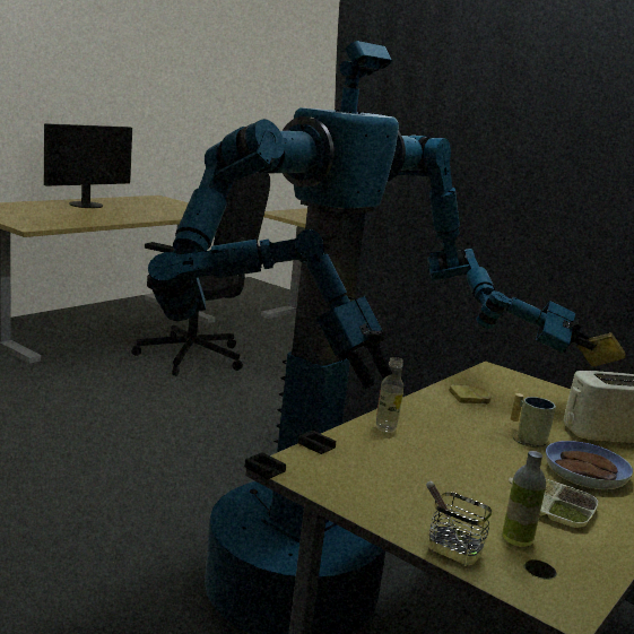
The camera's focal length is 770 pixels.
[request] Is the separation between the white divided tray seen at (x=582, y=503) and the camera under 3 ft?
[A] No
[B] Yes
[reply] [A]
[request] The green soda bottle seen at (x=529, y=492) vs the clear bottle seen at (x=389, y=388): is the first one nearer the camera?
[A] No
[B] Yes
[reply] [B]
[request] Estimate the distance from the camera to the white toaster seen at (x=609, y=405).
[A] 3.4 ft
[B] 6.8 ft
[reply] [B]
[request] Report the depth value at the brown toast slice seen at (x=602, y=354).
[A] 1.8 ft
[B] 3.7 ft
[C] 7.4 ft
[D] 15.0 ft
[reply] [C]
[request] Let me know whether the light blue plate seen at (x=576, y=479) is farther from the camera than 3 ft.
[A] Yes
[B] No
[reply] [A]
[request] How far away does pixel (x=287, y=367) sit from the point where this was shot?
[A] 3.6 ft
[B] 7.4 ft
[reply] [B]
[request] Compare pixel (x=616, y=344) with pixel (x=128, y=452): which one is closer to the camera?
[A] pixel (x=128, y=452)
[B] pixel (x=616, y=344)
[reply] [B]
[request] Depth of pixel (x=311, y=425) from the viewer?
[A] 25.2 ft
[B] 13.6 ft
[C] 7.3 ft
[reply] [C]
